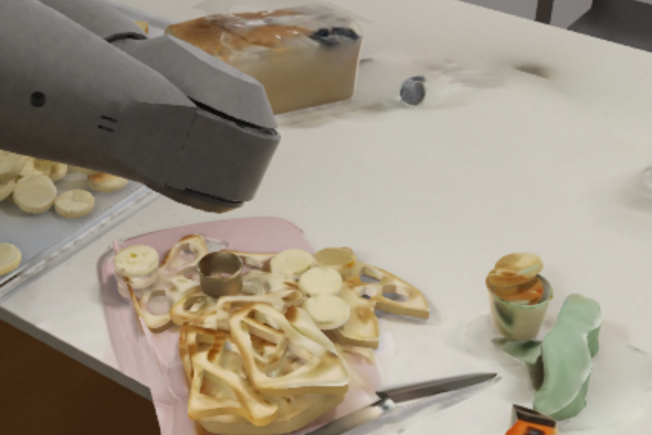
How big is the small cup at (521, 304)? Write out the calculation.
Actual span ≈ 9.6 cm
Edges: (515, 253), (526, 340)
Span in pixels = √((526 − 515)² + (340 − 253)²) = 88 px
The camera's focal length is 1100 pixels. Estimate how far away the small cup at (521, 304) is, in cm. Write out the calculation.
Depth = focal length × actual span ÷ span in pixels = 1100 × 9.6 ÷ 88 = 120.0 cm
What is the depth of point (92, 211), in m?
1.405
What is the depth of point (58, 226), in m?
1.378
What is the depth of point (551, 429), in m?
1.042
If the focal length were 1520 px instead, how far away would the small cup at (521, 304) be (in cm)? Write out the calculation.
Depth = focal length × actual span ÷ span in pixels = 1520 × 9.6 ÷ 88 = 165.8 cm
